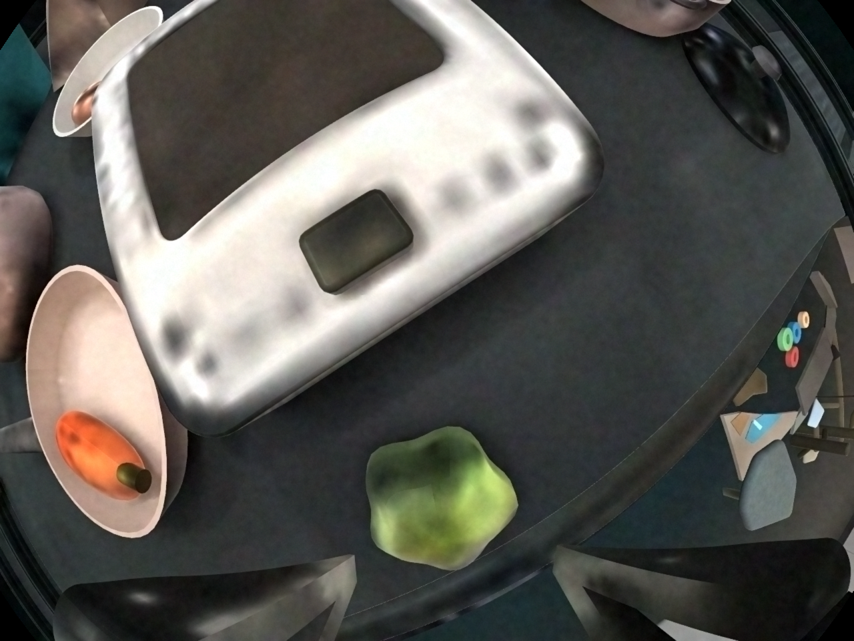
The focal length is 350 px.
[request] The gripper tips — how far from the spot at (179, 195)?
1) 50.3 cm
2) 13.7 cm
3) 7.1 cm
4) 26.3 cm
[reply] 2
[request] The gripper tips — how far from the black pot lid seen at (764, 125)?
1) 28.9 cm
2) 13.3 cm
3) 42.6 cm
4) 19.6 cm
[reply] 1
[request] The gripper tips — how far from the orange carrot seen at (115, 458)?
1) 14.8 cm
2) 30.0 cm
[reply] 1
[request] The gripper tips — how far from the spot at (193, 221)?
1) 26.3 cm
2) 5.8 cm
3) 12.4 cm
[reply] 3
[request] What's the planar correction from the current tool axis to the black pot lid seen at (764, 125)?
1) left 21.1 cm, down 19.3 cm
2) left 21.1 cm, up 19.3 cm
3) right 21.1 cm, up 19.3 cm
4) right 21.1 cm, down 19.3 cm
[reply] 3
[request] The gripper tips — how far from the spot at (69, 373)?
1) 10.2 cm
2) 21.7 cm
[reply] 2
